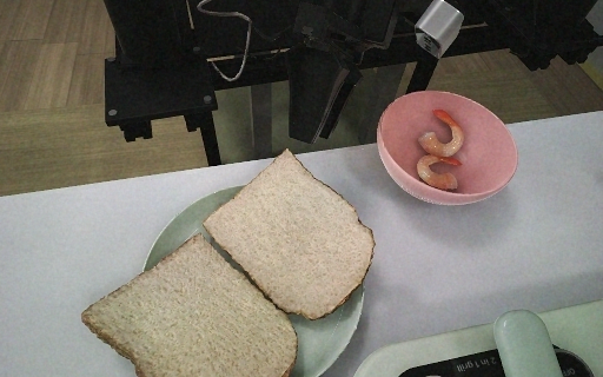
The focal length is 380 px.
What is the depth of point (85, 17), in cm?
174.7
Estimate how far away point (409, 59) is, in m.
0.611
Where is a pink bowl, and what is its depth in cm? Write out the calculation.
Location: (495, 150)
Endpoints: (378, 147), (517, 147)
Size in pixels = 517 − 378 = 139 px
Physical size ≈ 13.5 cm
Distance from the camera = focal length × physical size / size in pixels = 380 × 13.5 / 139 = 36.9 cm
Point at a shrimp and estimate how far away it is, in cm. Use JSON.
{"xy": [435, 145], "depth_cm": 39.9}
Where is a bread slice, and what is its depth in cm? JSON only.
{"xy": [173, 328], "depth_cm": 26.4}
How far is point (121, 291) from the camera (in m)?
0.271
